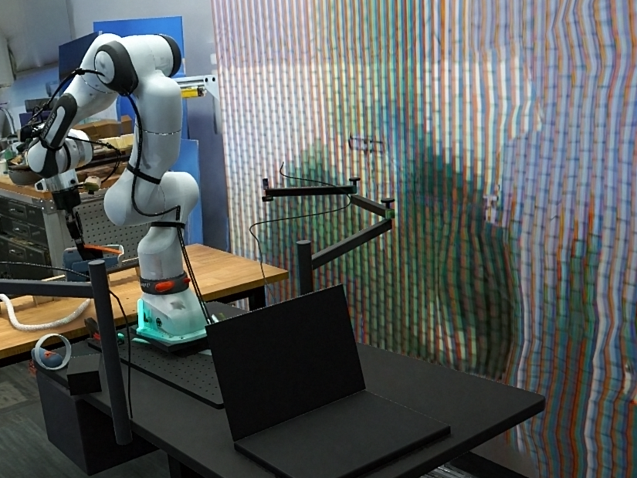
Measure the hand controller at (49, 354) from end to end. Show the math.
Physical size ~ 9.3 cm
Endpoints: (40, 364), (66, 338)
Apparent size = sqrt((66 - 40)**2 + (364 - 338)**2) = 37 px
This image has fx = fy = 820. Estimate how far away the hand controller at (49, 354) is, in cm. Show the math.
Distance = focal length * physical size / apparent size = 820 * 9.3 / 37 = 206.1 cm
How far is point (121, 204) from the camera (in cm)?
193.1
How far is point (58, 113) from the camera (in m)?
2.007
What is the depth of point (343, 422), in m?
1.595
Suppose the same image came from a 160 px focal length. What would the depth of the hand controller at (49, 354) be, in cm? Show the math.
Distance = focal length * physical size / apparent size = 160 * 9.3 / 37 = 40.2 cm
